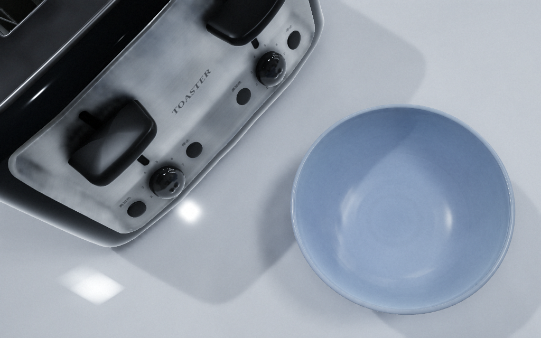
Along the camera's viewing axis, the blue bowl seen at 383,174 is 34.0 cm out.
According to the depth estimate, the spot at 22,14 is 38.4 cm from the camera.
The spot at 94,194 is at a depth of 29.8 cm.
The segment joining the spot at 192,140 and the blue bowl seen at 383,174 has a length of 14.2 cm.
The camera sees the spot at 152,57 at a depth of 25.9 cm.
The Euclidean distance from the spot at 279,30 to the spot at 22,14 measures 22.0 cm.
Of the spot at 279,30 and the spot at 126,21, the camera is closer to the spot at 126,21.
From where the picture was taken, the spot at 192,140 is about 33.1 cm away.
